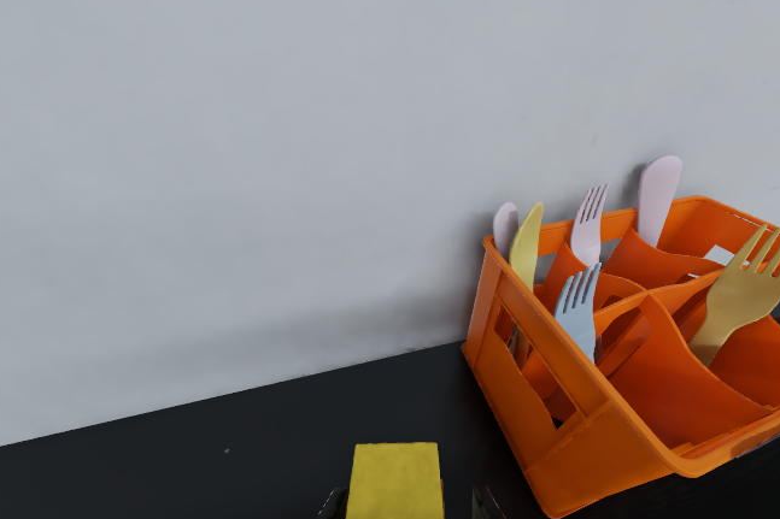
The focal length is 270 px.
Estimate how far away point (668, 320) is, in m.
0.14
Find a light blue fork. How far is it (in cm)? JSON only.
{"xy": [570, 319], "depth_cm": 13.6}
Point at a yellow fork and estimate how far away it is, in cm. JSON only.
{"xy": [726, 306], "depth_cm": 15.8}
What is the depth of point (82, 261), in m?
0.13
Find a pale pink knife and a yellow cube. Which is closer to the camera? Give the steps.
Pale pink knife: at (650, 225), depth ≈ 20.1 cm
Yellow cube: at (400, 487), depth ≈ 10.2 cm
Depths: 10.2 < 20.1
Answer: yellow cube
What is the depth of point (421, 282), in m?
0.21
